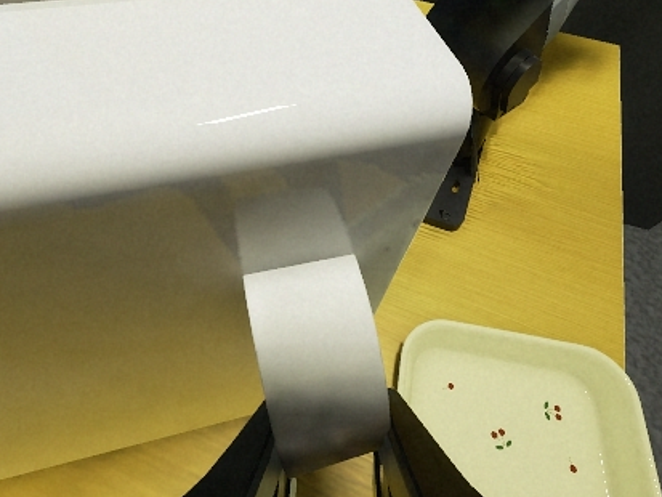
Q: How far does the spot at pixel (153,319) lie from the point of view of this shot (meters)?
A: 0.072 m
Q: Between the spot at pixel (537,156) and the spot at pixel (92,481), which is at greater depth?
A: the spot at pixel (537,156)
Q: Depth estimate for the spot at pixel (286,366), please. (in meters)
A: 0.062 m
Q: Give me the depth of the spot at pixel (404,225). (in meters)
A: 0.064 m
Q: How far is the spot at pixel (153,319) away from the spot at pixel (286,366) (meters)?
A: 0.030 m
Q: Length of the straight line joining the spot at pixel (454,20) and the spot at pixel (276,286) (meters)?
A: 0.269 m
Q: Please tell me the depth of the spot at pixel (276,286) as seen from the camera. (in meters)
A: 0.065 m
